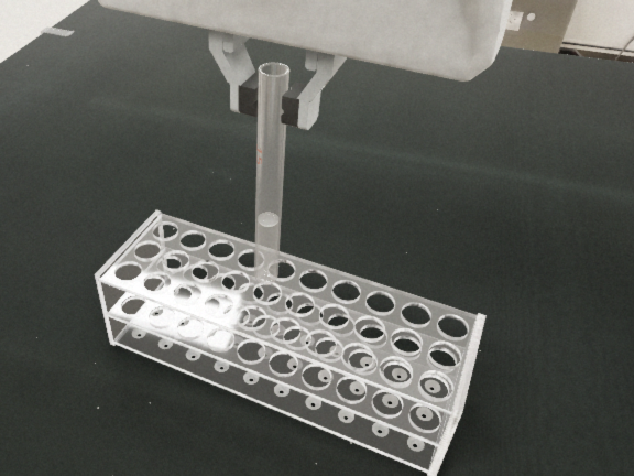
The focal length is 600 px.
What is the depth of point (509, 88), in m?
0.786
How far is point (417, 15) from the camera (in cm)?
24.1
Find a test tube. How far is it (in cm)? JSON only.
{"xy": [274, 78], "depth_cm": 29.6}
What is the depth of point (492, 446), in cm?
40.2
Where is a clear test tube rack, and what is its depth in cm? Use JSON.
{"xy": [254, 332], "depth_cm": 38.1}
